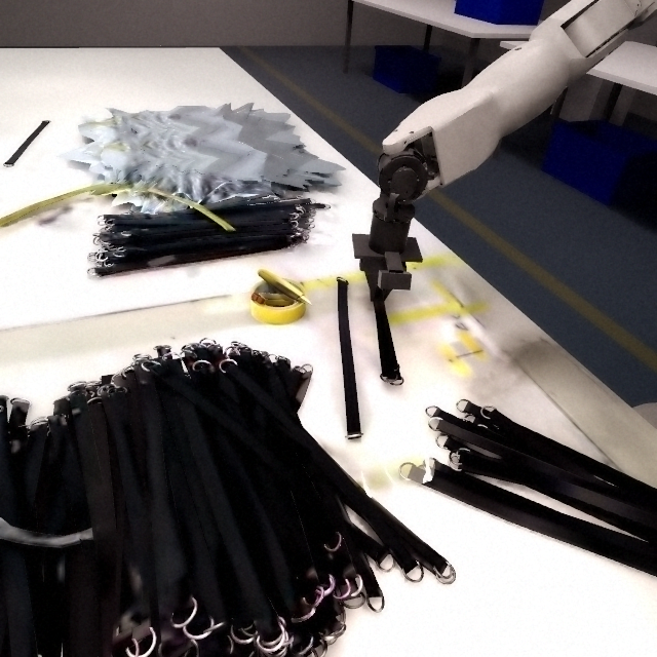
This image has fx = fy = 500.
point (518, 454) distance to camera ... 60.6 centimeters
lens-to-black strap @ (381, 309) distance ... 79.9 centimeters
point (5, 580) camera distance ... 44.5 centimeters
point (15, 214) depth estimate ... 100.8 centimeters
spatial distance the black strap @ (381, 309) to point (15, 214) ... 76.5 centimeters
